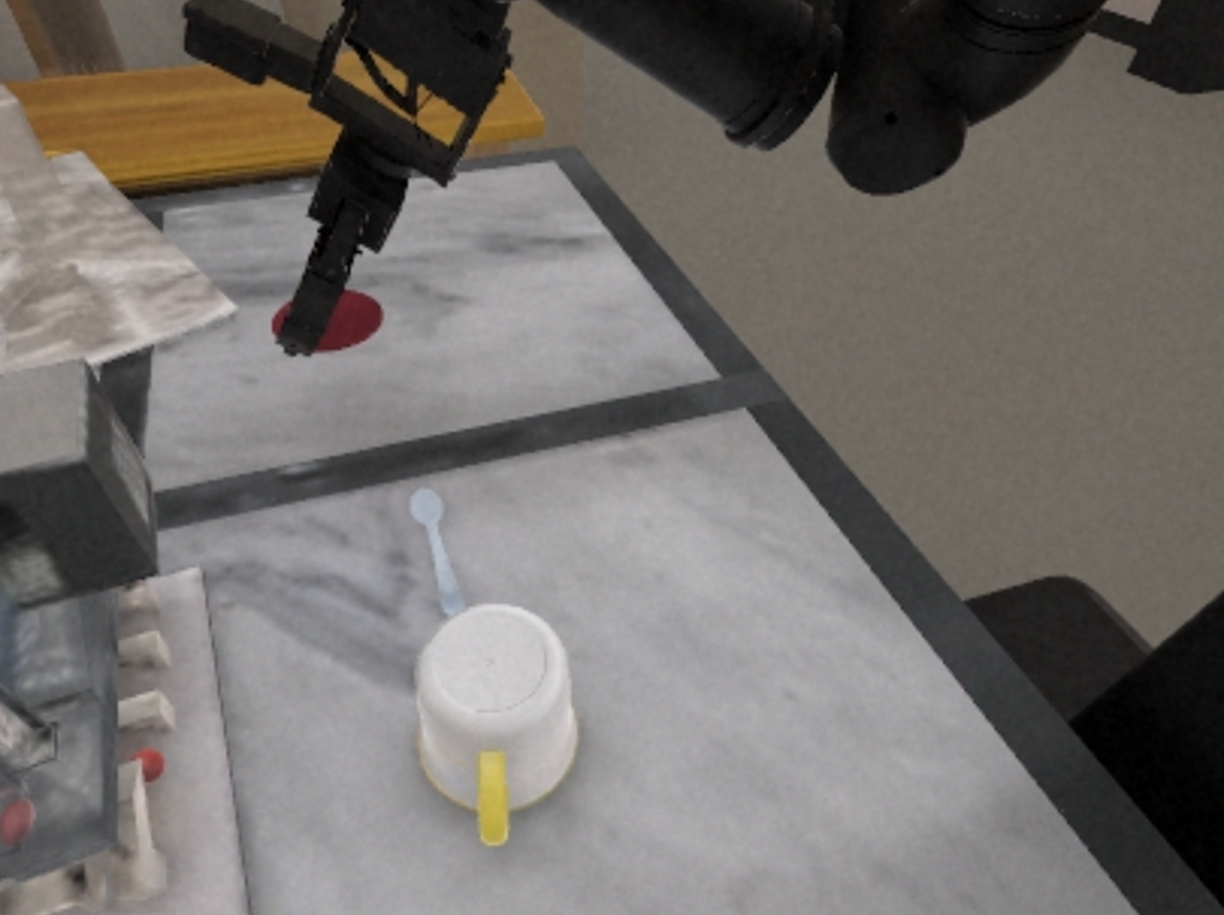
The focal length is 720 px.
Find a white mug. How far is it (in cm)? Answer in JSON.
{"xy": [515, 747], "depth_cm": 38.6}
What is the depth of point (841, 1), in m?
0.456
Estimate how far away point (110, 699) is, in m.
0.415
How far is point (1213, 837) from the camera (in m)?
0.436
